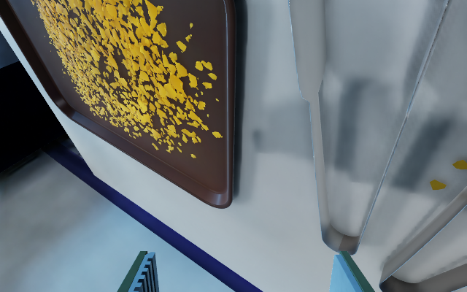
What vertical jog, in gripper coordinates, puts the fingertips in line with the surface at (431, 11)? Up by 0.121 meters
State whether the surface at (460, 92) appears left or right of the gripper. Right
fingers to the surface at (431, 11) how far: Approx. 0.154 meters
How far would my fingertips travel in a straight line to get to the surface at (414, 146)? Approx. 0.134 meters
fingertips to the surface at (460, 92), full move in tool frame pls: Right by 0.114 meters; up by 0.083 meters; forward by 0.036 meters
